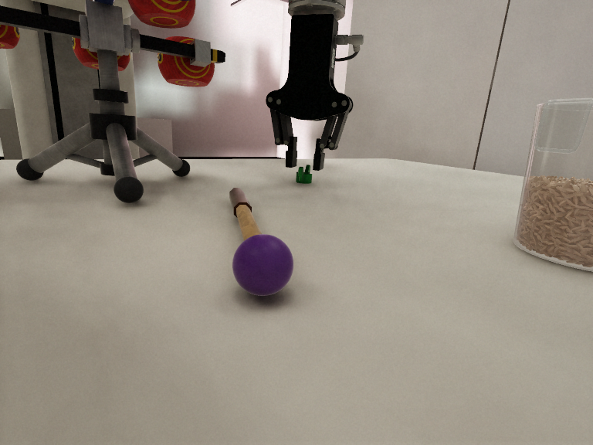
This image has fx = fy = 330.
Operator: From where this photo was taken, how far away is the bar near x=40, y=19?
A. 0.236 metres
B. 0.160 metres
C. 0.108 metres
D. 0.349 metres
Robot: A.
Operator: camera distance: the spot at x=102, y=335 less than the tripod near x=125, y=130?
A. Yes
B. No
Robot: A.
Operator: What distance is there between the mallet near x=253, y=266 and the tripod near x=125, y=130?
A. 0.228 metres
B. 0.119 metres
Robot: A.
Operator: Please compute the straight-line distance between the spot at x=137, y=218 and the bar near x=40, y=19.
A. 0.169 metres
B. 0.335 metres
Robot: A.
